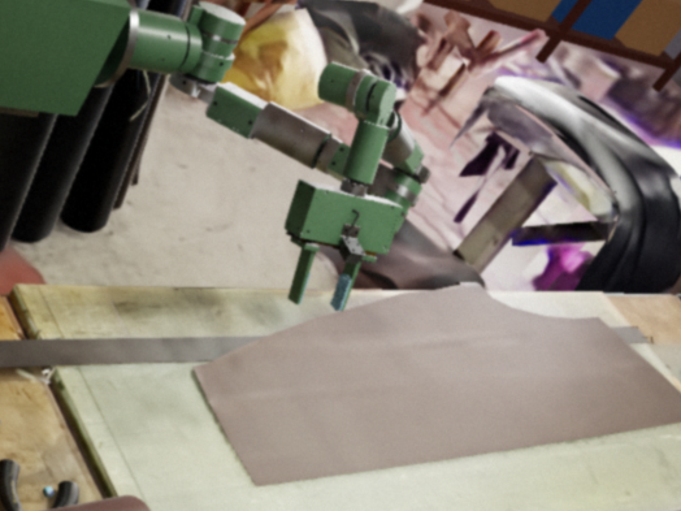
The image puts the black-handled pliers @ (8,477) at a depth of 1.4 m.
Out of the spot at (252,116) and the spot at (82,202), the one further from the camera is the spot at (82,202).
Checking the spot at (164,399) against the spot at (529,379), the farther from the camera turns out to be the spot at (529,379).
